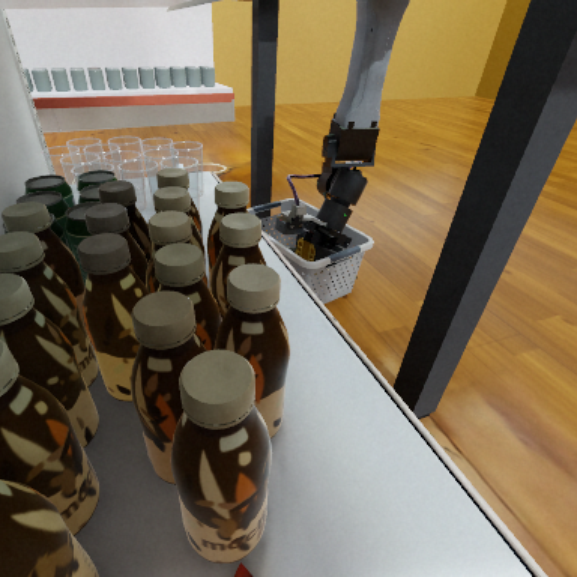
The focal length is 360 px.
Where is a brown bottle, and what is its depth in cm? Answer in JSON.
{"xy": [215, 456], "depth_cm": 17.1}
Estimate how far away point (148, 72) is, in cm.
187.2
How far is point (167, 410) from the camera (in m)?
0.219
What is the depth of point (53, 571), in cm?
16.2
